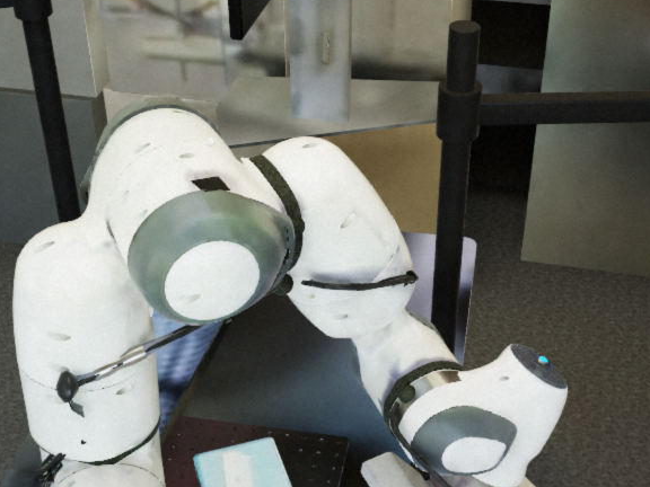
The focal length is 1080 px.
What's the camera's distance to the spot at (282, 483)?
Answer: 1.41 m or so.
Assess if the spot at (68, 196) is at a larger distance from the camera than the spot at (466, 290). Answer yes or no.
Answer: no
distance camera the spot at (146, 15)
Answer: Its depth is about 2.73 m.
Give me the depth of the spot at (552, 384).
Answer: That's 1.06 m.
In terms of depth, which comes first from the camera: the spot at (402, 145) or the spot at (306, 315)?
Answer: The spot at (306, 315), by the look of it.
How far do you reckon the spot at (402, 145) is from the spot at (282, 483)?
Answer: The distance is about 1.46 m.
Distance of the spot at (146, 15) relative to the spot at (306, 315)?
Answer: Around 1.99 m, point to point.
